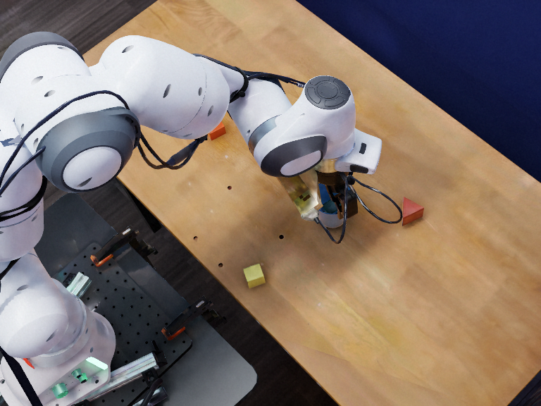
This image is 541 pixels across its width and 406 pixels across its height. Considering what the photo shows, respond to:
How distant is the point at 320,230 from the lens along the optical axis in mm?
1492

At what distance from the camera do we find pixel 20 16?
2.82m

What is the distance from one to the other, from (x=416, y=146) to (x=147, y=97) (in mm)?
818

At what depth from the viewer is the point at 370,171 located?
123.9cm

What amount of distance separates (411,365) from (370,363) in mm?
74

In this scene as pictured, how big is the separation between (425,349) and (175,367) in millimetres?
466

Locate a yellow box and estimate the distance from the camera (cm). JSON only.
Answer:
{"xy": [256, 278], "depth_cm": 142.8}

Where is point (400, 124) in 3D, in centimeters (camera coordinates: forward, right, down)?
(158.8, 27.9, -16.8)

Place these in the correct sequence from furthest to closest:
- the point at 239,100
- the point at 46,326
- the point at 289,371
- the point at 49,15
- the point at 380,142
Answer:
the point at 49,15 > the point at 289,371 > the point at 380,142 > the point at 239,100 > the point at 46,326

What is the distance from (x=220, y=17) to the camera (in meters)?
1.77

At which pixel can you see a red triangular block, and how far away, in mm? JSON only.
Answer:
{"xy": [410, 210], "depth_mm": 1448}

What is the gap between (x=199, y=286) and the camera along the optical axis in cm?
224.7

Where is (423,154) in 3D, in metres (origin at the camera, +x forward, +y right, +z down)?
(1.550, 0.319, -0.102)

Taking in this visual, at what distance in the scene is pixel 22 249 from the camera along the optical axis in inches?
37.96

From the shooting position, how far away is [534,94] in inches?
62.49

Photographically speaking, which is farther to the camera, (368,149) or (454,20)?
(454,20)

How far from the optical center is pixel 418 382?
133.7 centimetres

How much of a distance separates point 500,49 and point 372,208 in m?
0.45

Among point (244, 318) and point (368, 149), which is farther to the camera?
point (244, 318)
